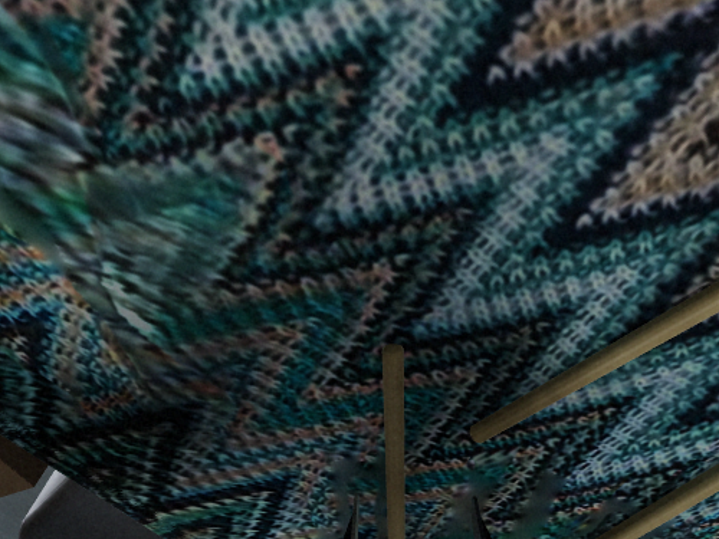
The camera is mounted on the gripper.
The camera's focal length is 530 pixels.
Next: point [649, 339] or point [65, 492], which is closer to the camera?

point [649, 339]

what is distance of point [390, 401] to the camera

6.1 in

How far from point [65, 492] is point [683, 486]?

24.2 in

